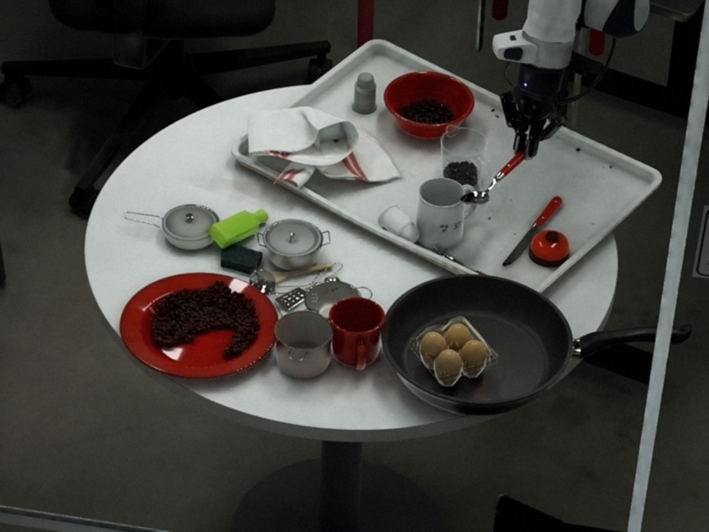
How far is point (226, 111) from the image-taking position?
4856mm

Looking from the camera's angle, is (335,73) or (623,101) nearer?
(335,73)

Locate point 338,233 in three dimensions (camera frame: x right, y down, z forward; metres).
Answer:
(-0.027, -0.056, 4.610)

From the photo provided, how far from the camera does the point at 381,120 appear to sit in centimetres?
484.5

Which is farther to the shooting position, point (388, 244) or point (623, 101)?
point (623, 101)

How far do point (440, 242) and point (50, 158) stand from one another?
5.137ft

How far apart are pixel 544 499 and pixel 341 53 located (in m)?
1.477

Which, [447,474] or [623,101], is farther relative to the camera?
[623,101]

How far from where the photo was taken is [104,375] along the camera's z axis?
5.373 meters

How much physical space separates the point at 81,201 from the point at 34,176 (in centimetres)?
18.0

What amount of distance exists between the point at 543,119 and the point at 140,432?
117.6 cm

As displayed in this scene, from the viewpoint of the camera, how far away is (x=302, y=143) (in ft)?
15.389

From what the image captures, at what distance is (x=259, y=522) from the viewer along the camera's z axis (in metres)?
5.057

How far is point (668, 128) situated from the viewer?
6057mm

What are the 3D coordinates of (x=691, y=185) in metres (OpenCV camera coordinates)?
(0.455, -0.108, 3.629)

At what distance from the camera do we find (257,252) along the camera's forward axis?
4.538m

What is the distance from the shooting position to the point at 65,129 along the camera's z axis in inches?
235.05
